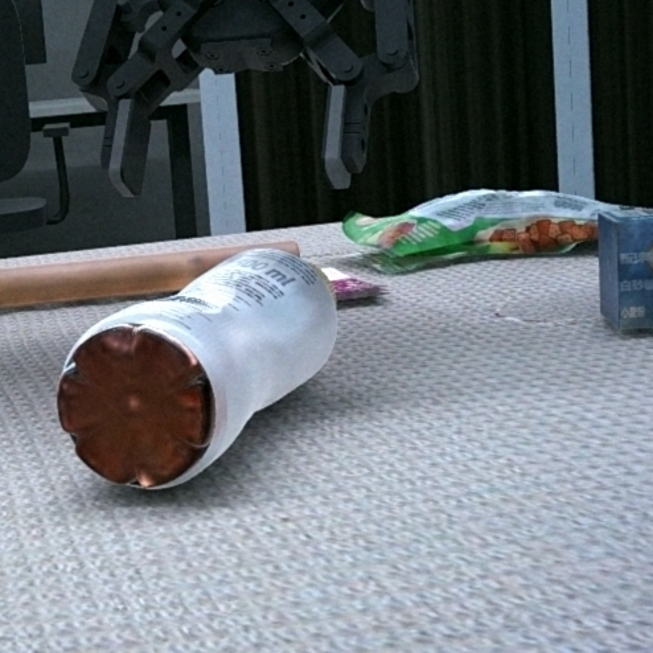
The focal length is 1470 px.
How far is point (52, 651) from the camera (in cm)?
37.5
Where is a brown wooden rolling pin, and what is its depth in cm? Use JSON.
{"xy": [164, 278], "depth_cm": 89.5}
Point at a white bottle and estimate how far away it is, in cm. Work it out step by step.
Location: (142, 414)
Endpoints: (165, 298), (235, 437)
Apparent size = √((235 - 165)² + (437 - 298)²) = 156 px
Actual size ≈ 5.3 cm
Distance from the camera = focal length · actual size / apparent size = 1470 · 5.3 / 156 = 49.9 cm
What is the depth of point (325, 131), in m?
0.592
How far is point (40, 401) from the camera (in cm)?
65.2
